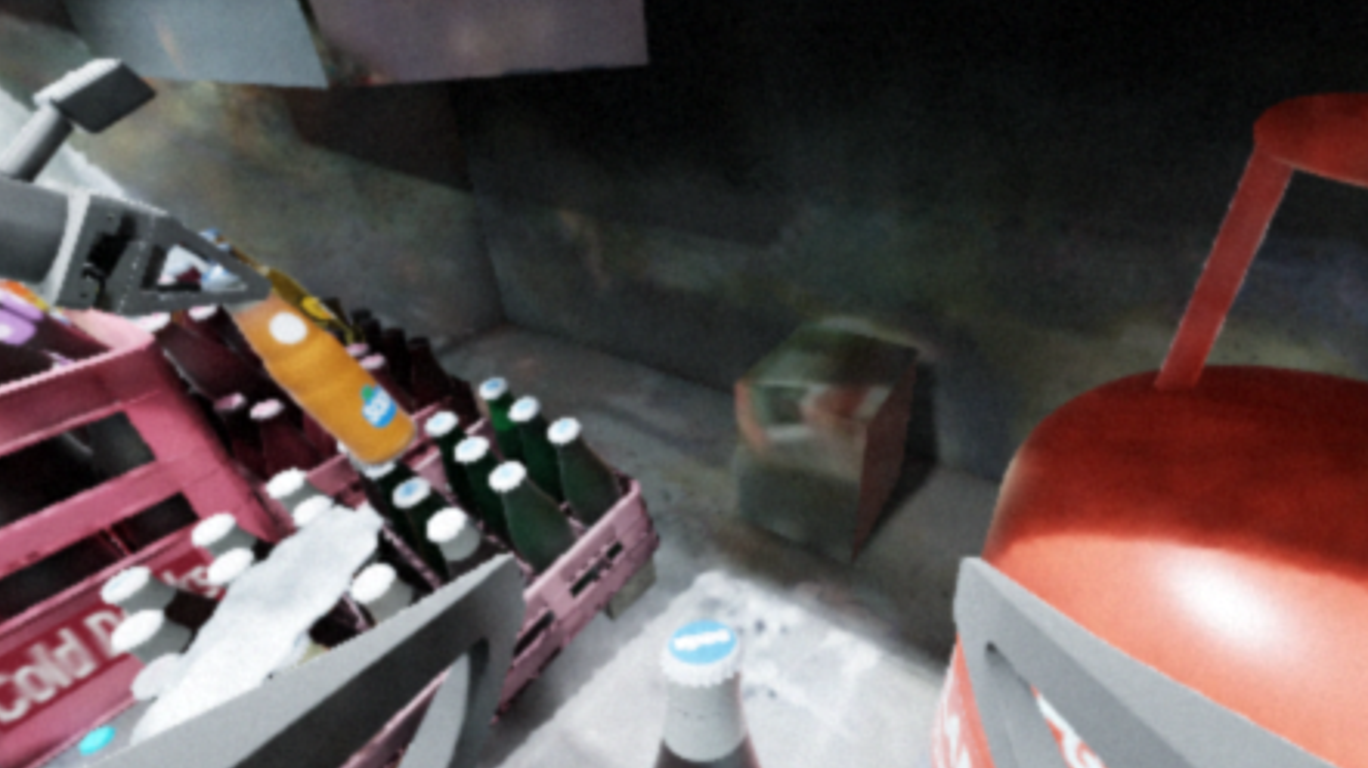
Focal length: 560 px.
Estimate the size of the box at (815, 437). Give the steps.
Actual size ≈ 28.4 cm
Endpoints: (791, 538), (842, 332)
Size in pixels = √((842 − 791)² + (538 − 332)²) = 212 px
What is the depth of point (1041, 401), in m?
0.745
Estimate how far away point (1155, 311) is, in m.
0.631
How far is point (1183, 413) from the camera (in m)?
0.275
